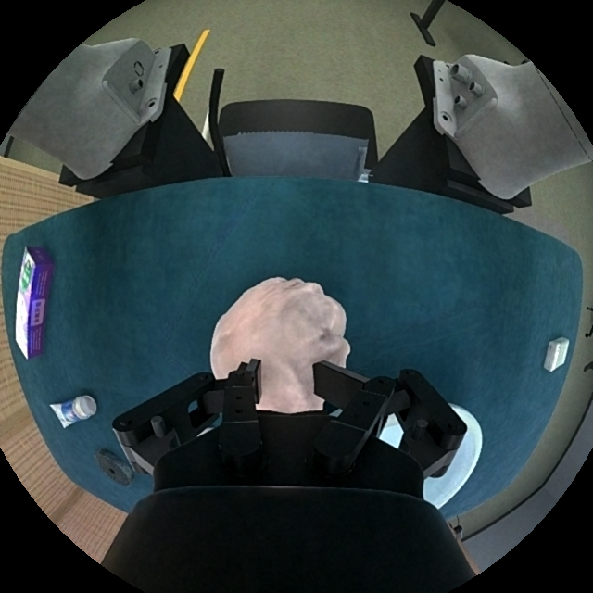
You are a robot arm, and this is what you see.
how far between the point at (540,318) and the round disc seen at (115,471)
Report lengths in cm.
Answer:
79.4 cm
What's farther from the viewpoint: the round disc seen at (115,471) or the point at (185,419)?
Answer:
The round disc seen at (115,471)
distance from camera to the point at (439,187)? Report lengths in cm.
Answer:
22.3 cm
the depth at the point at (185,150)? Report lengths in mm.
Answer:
290 mm
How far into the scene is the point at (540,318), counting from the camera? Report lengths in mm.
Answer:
228 mm
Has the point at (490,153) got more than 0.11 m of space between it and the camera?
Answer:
Yes
